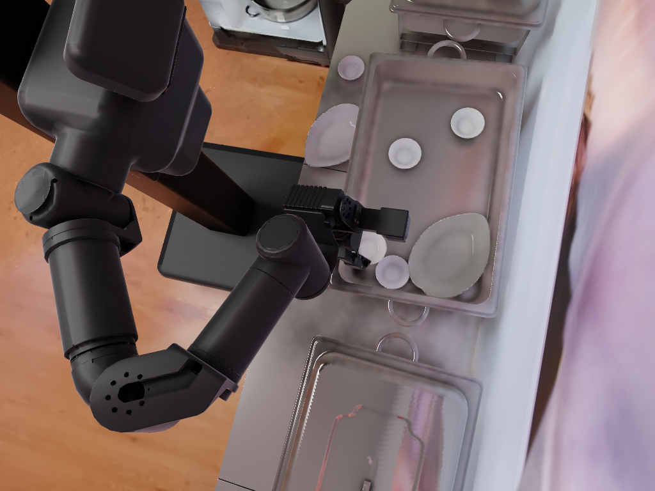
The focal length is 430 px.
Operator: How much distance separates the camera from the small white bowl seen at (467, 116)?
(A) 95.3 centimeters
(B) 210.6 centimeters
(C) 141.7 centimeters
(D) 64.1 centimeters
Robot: A
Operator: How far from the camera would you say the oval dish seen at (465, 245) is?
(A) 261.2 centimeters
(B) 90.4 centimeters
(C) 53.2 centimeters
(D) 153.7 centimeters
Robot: B
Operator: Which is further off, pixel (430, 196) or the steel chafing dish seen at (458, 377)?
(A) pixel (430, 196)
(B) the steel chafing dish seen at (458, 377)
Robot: A
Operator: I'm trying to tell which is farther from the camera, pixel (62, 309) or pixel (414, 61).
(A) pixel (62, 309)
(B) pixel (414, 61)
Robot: B
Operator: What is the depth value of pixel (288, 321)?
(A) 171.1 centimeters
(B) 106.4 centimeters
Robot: B
